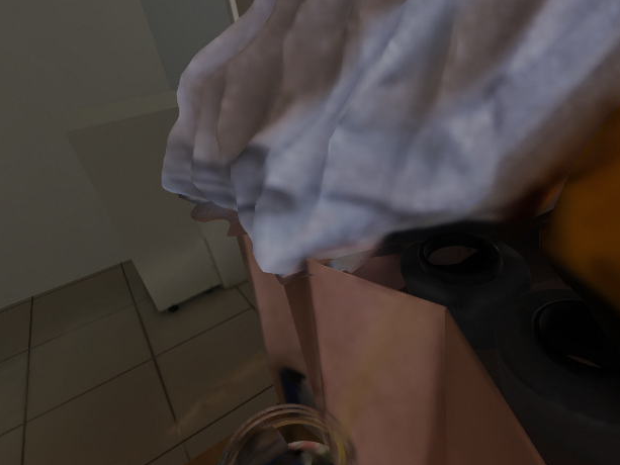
Estimate the true distance between the pink paper bag at pixel (409, 406) and the spot at pixel (569, 159).
(1) 39cm (2) 12cm (3) 22cm (4) 7cm
(2)

depth of the pink paper bag at pixel (409, 406)
(1) 3cm (2) 7cm (3) 13cm (4) 2cm
(3)

Please report the distance between the lens and the spot at pixel (488, 397).
(1) 5cm (2) 9cm (3) 3cm
(2)

